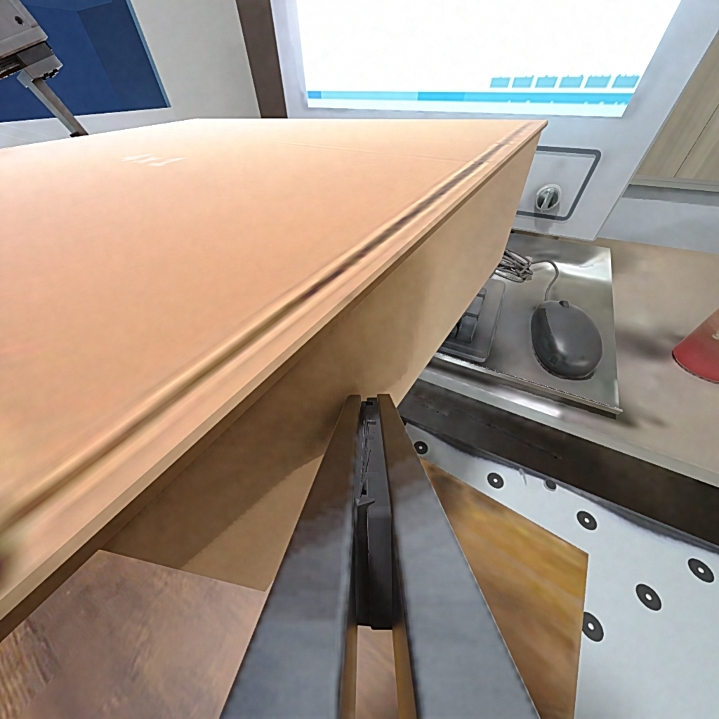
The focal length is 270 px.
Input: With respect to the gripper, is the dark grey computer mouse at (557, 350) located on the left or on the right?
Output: For the dark grey computer mouse at (557, 350), it's right.
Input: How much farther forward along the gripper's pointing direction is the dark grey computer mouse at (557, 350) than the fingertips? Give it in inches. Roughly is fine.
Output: About 8 in.
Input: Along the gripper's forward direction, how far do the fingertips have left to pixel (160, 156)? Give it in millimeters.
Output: 86 mm or so.
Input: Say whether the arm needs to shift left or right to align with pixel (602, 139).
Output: I'm going with right.
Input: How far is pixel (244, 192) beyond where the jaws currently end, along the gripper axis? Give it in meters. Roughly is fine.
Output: Still 0.02 m.
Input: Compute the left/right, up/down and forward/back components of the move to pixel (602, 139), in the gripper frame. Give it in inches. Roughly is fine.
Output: The TCP reaches pixel (602, 139) after a tool-frame translation of 10 in right, 9 in up and 11 in forward.
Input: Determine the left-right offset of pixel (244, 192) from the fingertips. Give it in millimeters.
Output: About 43 mm left, I think.
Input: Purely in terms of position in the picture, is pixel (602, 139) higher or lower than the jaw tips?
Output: Pixel (602, 139) is higher in the picture.
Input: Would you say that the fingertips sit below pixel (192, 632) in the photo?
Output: No.
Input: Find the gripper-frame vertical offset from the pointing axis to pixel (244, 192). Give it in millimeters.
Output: In the end effector's frame, the vertical correction needed to align with pixel (244, 192) is 74 mm up.
